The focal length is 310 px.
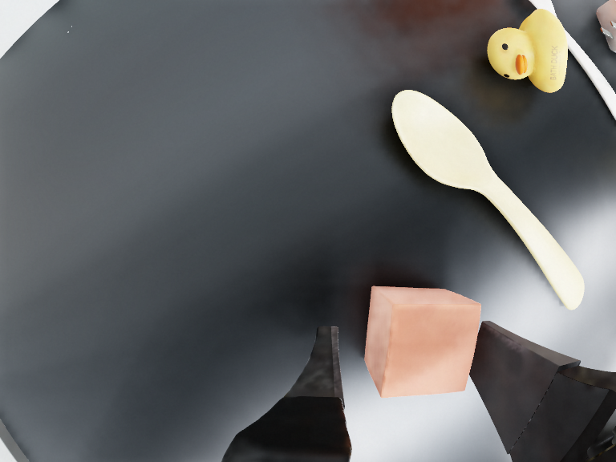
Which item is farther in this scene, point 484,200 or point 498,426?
point 484,200

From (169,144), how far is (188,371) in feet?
0.350

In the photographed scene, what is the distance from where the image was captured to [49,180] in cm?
12.7

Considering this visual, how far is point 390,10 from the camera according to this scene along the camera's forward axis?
12.9 cm

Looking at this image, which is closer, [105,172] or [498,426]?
[498,426]

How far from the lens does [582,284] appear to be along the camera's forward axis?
0.127 m

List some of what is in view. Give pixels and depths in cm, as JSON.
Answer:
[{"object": "white fork", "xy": [602, 86], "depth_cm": 12.5}, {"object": "salmon orange block", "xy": [431, 354], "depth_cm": 9.4}, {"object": "yellow rubber duck", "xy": [541, 49], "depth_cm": 9.7}, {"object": "yellow spoon", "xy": [455, 144], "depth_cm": 12.6}]

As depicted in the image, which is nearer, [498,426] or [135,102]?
[498,426]

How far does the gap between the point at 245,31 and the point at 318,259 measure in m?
0.116

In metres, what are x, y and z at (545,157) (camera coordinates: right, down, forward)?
(0.130, -0.040, 0.130)

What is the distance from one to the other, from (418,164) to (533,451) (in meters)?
0.118

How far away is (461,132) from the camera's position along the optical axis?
124mm

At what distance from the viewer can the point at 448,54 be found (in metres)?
0.129

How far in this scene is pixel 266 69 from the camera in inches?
5.04

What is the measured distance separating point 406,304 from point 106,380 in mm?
156

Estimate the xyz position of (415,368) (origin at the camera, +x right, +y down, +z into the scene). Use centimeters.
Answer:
(3.7, 4.7, 9.4)

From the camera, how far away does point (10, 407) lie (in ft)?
0.416

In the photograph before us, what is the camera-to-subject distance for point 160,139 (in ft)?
0.419
